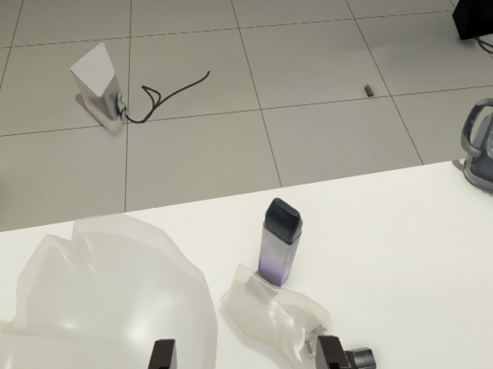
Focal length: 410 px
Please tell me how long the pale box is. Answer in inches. 10.1 inches
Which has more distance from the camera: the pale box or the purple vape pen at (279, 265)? The pale box
